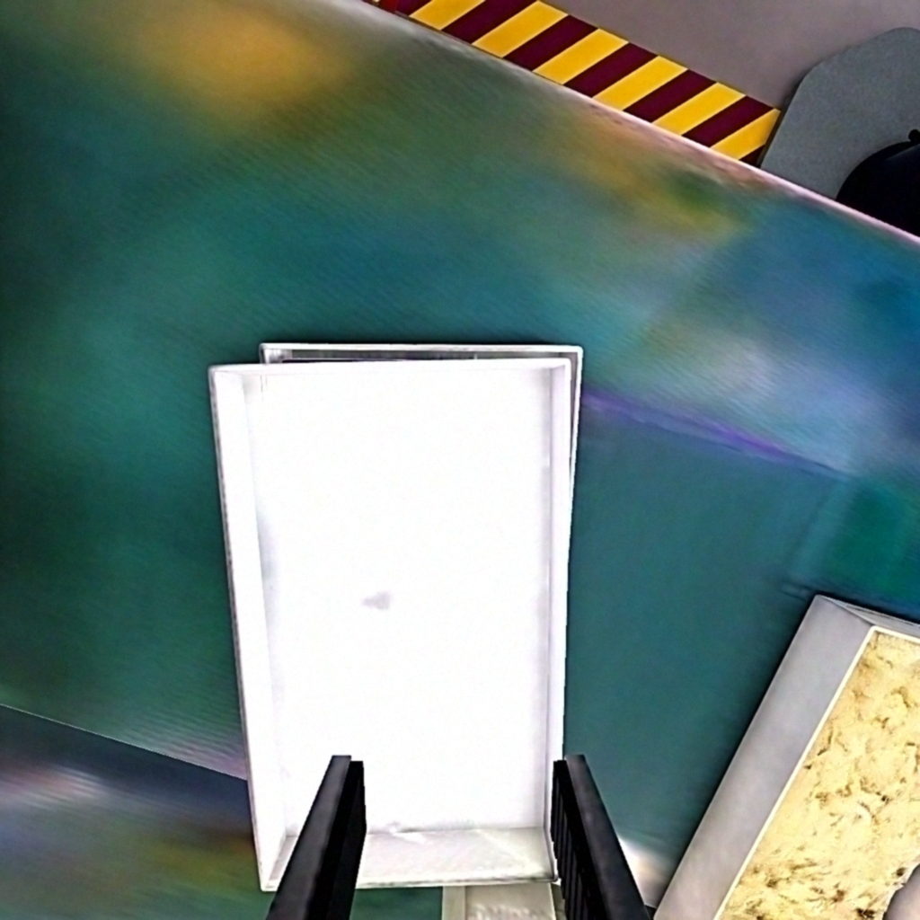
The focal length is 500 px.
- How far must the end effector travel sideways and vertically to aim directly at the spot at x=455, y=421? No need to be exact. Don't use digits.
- Left: zero centimetres, then up: eight centimetres
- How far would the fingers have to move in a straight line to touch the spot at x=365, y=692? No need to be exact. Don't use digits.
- Ten centimetres
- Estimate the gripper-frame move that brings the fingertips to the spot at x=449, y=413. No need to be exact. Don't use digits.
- Left: zero centimetres, then up: eight centimetres, then forward: eight centimetres
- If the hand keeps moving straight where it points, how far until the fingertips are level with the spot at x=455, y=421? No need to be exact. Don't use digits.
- Eight centimetres
